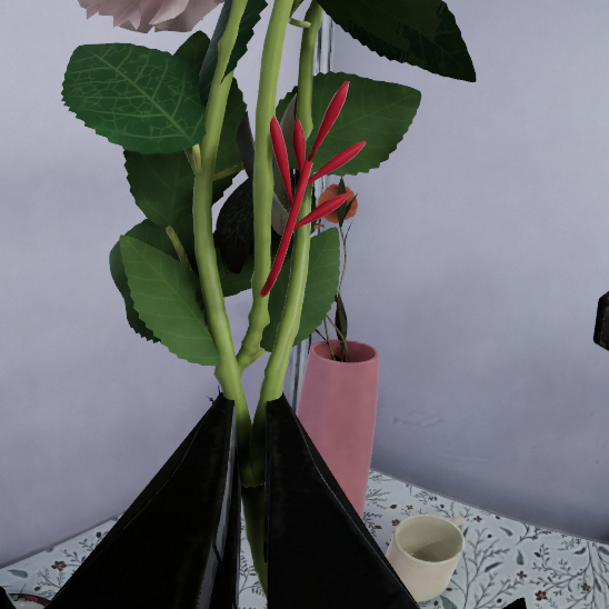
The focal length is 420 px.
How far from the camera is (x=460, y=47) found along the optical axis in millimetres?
82

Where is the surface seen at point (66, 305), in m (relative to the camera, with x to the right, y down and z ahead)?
(-0.264, 0.005, 0.418)

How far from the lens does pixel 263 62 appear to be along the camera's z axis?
6.6 centimetres

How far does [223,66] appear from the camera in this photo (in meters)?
0.088

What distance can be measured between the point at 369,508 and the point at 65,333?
51.0 centimetres

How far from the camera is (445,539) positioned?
482mm

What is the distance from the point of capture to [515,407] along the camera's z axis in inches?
24.45

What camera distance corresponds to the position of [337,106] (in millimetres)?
70

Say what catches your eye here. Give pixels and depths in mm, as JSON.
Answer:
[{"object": "orange-red flower spray", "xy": [345, 213], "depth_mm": 602}, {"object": "cream mug", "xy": [410, 549], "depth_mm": 511}]

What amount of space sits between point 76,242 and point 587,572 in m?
0.812

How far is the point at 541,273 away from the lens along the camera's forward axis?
563mm

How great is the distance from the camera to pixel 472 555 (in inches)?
20.06

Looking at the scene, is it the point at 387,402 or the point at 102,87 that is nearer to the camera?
the point at 102,87

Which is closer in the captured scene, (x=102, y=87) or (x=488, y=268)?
(x=102, y=87)

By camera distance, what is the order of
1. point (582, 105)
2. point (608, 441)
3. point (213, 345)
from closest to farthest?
point (213, 345)
point (582, 105)
point (608, 441)

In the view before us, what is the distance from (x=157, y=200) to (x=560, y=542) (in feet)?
2.365

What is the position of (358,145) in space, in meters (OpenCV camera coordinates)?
(0.011, -0.031, 0.078)

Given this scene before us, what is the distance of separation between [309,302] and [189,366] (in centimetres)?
52.3
